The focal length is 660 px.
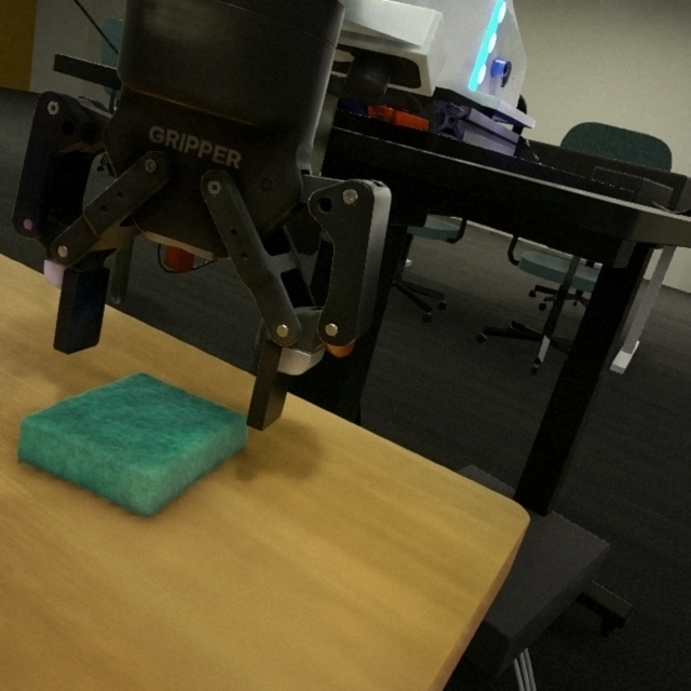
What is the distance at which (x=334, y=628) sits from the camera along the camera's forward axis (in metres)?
0.214

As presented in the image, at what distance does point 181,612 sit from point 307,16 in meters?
0.193

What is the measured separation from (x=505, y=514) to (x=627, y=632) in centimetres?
138.3

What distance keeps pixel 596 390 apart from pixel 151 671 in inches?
52.56

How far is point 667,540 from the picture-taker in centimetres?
190.4

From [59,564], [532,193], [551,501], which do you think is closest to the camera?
[59,564]

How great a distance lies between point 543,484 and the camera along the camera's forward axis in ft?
4.783

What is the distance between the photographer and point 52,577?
0.663ft

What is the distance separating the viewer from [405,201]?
613mm

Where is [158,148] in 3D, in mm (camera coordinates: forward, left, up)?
(248, 70, 74)

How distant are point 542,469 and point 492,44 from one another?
3.555 feet

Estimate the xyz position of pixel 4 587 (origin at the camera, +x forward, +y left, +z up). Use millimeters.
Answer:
(193, 99, -71)

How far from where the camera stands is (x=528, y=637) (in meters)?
1.156

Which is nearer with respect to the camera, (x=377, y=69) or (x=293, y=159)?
(x=293, y=159)

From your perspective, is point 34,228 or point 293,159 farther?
point 34,228

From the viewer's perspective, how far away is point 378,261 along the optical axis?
0.823 feet

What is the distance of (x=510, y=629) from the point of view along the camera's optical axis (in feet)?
3.545
